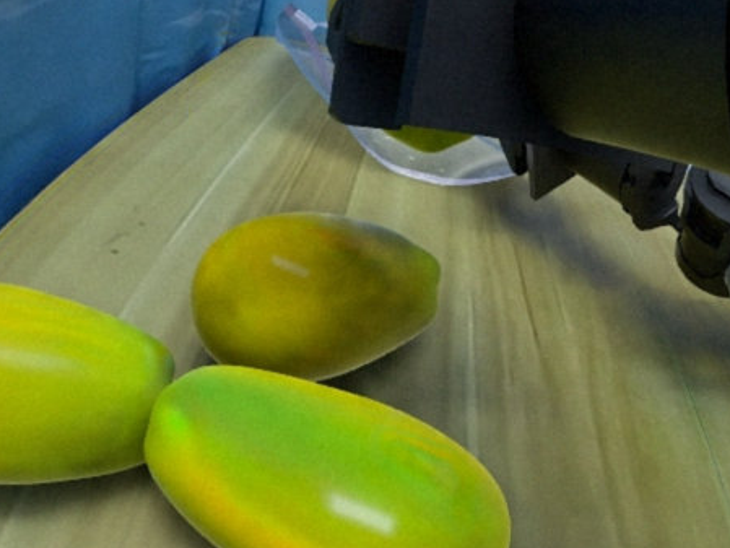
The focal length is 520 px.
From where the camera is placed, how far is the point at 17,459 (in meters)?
0.124

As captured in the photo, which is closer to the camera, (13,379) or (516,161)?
(13,379)

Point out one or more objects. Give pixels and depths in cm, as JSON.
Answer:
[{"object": "green tinged papaya", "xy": [278, 509], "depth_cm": 11.5}, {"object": "yellow papaya", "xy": [353, 298], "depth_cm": 18.2}]

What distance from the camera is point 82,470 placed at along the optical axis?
0.140 meters

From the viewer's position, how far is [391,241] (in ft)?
0.684

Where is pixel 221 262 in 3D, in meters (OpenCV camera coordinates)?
(-0.049, -0.004, 0.173)

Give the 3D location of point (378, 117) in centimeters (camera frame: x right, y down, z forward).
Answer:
(0.3, -4.1, 13.2)

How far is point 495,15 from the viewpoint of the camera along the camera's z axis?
10.2 centimetres

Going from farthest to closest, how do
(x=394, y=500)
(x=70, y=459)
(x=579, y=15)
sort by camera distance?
(x=70, y=459)
(x=394, y=500)
(x=579, y=15)

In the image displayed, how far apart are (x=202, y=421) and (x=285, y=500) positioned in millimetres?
32

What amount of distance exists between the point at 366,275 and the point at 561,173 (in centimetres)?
20.7

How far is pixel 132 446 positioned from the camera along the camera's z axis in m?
0.148

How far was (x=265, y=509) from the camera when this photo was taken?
4.57 inches

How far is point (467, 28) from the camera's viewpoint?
0.332ft

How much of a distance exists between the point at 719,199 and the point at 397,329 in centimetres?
17.6

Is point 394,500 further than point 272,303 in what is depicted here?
No

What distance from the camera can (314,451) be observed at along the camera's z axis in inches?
4.78
